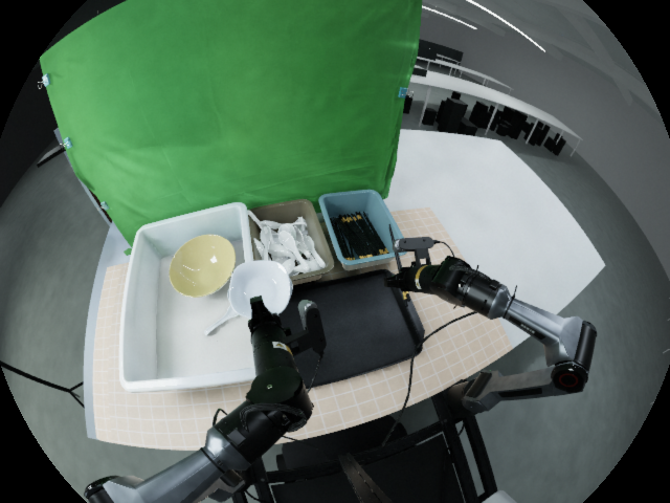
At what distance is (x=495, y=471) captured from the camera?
829 mm

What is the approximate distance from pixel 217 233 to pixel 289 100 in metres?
0.47

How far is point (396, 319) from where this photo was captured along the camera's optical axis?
2.207 feet

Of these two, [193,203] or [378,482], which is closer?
[378,482]

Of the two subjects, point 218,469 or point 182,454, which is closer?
point 218,469

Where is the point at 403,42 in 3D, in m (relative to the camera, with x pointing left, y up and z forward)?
(-0.180, 0.549, 0.456)

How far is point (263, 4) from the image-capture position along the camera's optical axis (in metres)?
0.31

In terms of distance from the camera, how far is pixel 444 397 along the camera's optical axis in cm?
53.0

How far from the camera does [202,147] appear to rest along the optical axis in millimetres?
546

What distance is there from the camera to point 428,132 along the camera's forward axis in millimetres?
1483

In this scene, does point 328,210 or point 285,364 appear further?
point 328,210

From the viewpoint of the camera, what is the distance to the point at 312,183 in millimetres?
782

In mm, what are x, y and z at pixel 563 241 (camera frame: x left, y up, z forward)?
(-1342, 58, 980)

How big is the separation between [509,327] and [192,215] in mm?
1116

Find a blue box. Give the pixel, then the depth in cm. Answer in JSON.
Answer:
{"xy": [330, 205], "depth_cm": 85.9}

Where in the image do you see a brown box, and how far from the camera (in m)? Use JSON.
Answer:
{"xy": [288, 210], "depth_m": 0.808}

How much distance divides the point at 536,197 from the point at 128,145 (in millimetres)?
2035

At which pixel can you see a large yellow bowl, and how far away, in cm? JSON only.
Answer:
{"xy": [211, 267], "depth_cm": 70.4}

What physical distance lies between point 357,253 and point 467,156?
3.769 feet

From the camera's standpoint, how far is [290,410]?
0.18 meters

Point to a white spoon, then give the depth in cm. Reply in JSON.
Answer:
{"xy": [284, 236], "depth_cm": 73.4}
